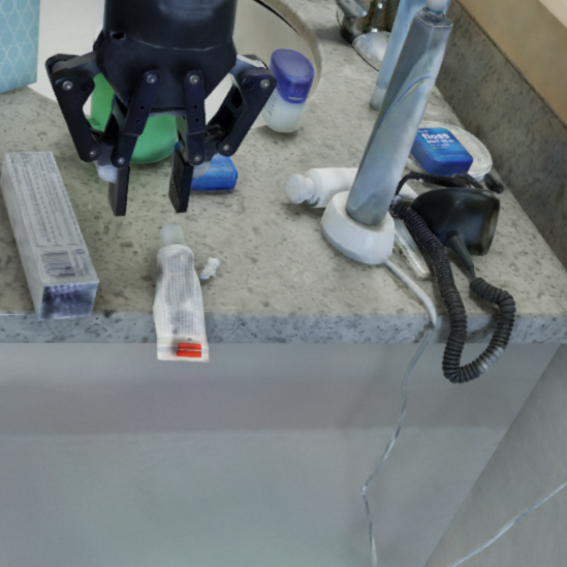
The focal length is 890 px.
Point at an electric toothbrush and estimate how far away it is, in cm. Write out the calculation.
Position in the image: (403, 85)
Edges: (361, 223), (436, 14)
Apparent span = √((436 - 361)² + (223 - 14)²) = 222 px
True span ≈ 15.2 cm
Depth = focal length × true span / apparent span = 890 × 15.2 / 222 = 60.9 cm
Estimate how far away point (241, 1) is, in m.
1.053
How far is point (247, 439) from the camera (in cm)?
73.7
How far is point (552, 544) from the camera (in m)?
0.741
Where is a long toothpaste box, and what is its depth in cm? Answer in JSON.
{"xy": [39, 222], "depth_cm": 57.3}
